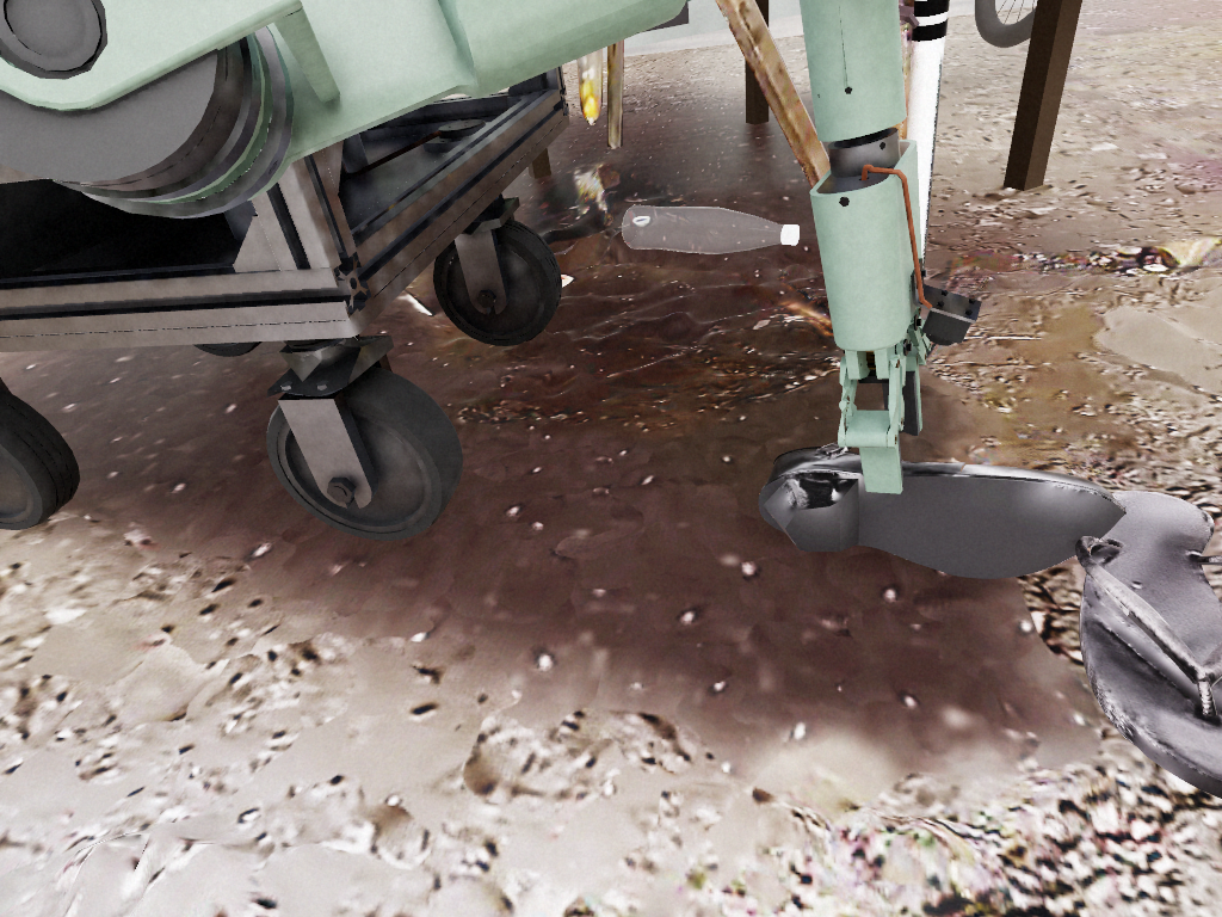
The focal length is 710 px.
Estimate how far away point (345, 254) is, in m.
0.384
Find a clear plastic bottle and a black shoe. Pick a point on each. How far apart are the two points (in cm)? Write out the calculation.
Clear plastic bottle: at (642, 228), depth ~ 107.7 cm
Black shoe: at (955, 537), depth ~ 49.2 cm
Offset across the image ~ 44.4 cm
Depth offset = 107.7 - 49.2 = 58.5 cm
Straight-line distance = sqrt(offset across the image**2 + depth offset**2) = sqrt(44.4**2 + 58.5**2) = 73.4 cm
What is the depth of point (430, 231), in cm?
47.6
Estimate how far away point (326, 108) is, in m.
0.270
